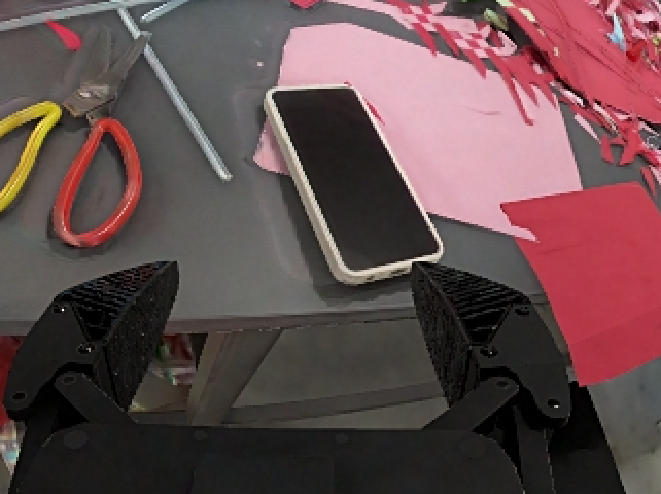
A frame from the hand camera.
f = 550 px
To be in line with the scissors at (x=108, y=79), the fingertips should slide 144 mm to the left.
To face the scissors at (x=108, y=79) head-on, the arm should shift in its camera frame up.
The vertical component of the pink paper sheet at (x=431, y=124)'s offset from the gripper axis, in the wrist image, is 1 mm up.
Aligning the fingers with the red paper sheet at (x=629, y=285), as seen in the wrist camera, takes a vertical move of 117 mm down.
